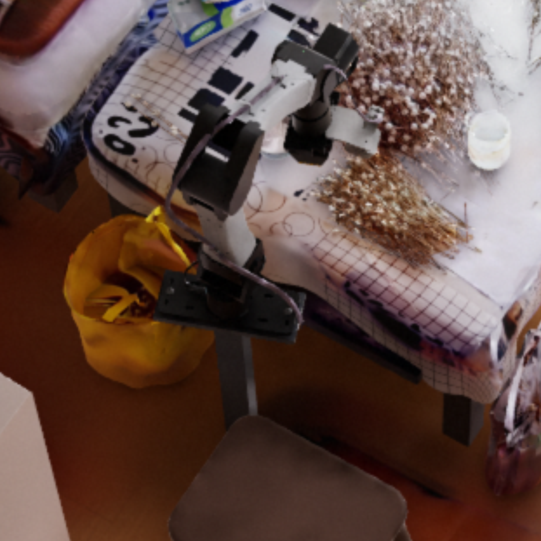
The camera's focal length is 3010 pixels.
Q1. Estimate depth: the small stool @ 261,540. Answer in feet.
A1. 14.4

Q2. Estimate depth: point 251,420. Answer in feet.
A2. 14.7

Q3. Estimate depth: the white table sheet @ 531,164. Answer in feet.
A3. 14.7

Q4. Estimate depth: point 534,254. Answer in feet.
A4. 14.5

Q5. Estimate depth: the plastic waste bag @ 527,449. Answer in feet.
A5. 14.9

Q6. Estimate depth: point 381,517. Answer in feet.
A6. 14.4

